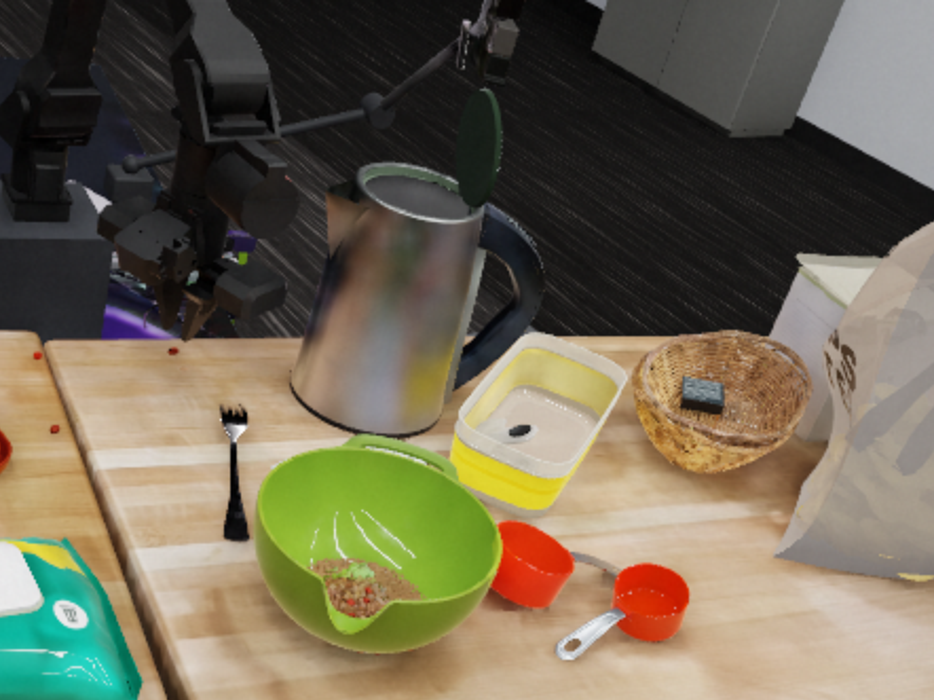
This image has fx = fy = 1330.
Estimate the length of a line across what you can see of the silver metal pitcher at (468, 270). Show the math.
Real span ~ 21.3 cm
Opposite edges: (329, 243), (544, 286)
Span in pixels = sqrt((544 - 329)**2 + (286 - 243)**2) = 219 px
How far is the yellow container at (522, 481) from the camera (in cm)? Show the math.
Real span ~ 11.8 cm
Opposite edges: (475, 391), (587, 453)
Span in pixels = sqrt((587 - 475)**2 + (453 - 391)**2) = 128 px
Distance = focal length * real span / span in pixels = 1330 * 11.8 / 128 = 122.6 cm
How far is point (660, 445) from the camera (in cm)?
131.0
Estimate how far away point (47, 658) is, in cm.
85.6
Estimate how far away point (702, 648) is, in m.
1.108
